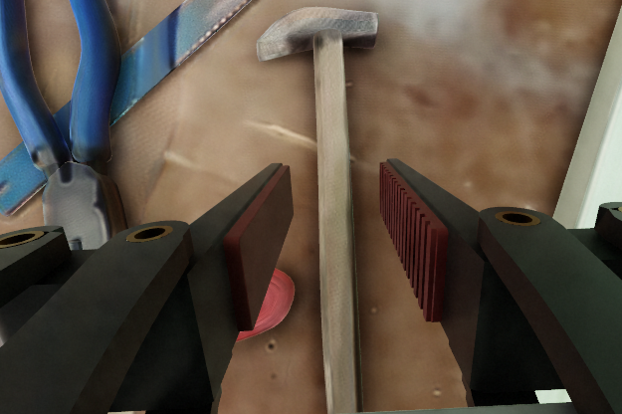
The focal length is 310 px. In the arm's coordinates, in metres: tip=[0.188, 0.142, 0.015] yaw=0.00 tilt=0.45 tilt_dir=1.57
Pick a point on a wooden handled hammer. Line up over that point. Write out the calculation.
Wooden handled hammer: at (334, 231)
Going straight down, the gripper lands at: (336, 199)
Error right in the image ≈ -0.002 m
Error up in the image ≈ -0.016 m
Image right, in the arm's axes = (cos(yaw), sin(yaw)) = (cos(0.00), sin(0.00)) = (1.000, 0.000)
Image up, in the arm's axes = (-sin(yaw), cos(yaw)) = (0.000, 1.000)
Move = error right · image right + error up · image up = -0.002 · (1.000, 0.000) + (-0.016) · (0.000, 1.000) = (-0.002, -0.016) m
New position = tip + move = (0.188, 0.142) + (-0.002, -0.016) = (0.186, 0.126) m
Distance to move = √((-0.002)² + (-0.016)²) = 0.016 m
Lined up before the move (within 0.02 m)? 0.016 < 0.02, so yes
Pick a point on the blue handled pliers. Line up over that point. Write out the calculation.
Blue handled pliers: at (65, 195)
Going straight down, the gripper lands at: (336, 199)
Error right in the image ≈ -0.134 m
Error up in the image ≈ 0.007 m
Image right, in the arm's axes = (cos(yaw), sin(yaw)) = (cos(0.00), sin(0.00)) = (1.000, 0.000)
Image up, in the arm's axes = (-sin(yaw), cos(yaw)) = (0.000, 1.000)
Move = error right · image right + error up · image up = -0.134 · (1.000, 0.000) + 0.007 · (0.000, 1.000) = (-0.134, 0.007) m
New position = tip + move = (0.188, 0.142) + (-0.134, 0.007) = (0.054, 0.149) m
Distance to move = √((-0.134)² + 0.007²) = 0.134 m
Lined up before the move (within 0.02 m)? 0.134 ≥ 0.02, so no
